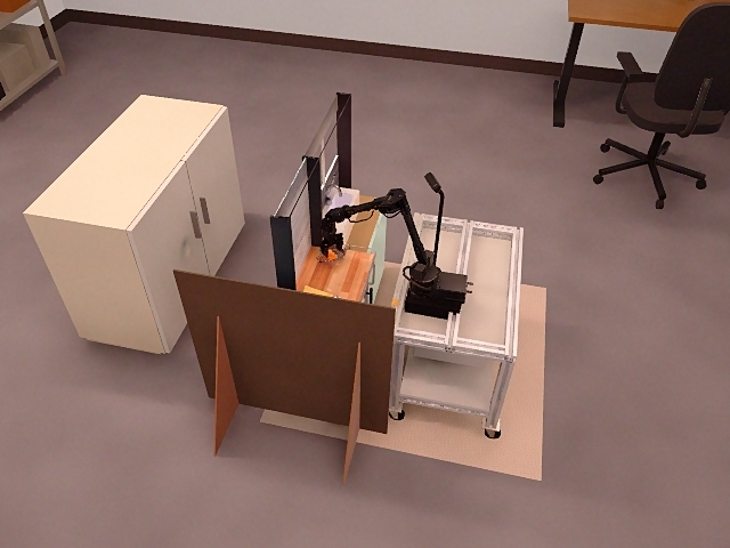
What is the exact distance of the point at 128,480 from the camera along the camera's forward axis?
7.273 feet

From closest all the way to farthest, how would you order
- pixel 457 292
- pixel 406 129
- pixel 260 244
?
pixel 457 292
pixel 260 244
pixel 406 129

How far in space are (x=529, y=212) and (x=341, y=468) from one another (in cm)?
178.8

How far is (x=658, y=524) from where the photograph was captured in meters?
2.13

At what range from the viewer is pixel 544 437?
2.37 m

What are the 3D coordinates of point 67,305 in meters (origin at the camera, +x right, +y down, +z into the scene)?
(-1.186, 0.125, 2.500)

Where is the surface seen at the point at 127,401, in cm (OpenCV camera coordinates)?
(-93.3, 49.9, 245.5)

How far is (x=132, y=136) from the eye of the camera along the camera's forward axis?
254.8cm

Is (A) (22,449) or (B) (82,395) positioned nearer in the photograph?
(A) (22,449)

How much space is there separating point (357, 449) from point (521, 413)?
658 millimetres

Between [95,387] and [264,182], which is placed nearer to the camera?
[95,387]

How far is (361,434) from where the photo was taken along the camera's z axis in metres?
2.36

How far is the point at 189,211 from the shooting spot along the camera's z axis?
2.54 m

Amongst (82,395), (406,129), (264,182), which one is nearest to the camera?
(82,395)

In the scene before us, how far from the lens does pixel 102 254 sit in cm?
223.6

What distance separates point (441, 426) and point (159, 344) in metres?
1.18

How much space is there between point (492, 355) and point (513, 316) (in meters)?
0.18

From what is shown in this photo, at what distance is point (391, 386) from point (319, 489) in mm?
438

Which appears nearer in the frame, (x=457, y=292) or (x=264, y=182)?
(x=457, y=292)

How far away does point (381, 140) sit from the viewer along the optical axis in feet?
12.64

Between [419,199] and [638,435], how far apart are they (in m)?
1.64

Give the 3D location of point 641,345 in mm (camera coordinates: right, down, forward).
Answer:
(1193, 307, 2700)

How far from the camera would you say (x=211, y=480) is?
87.47 inches
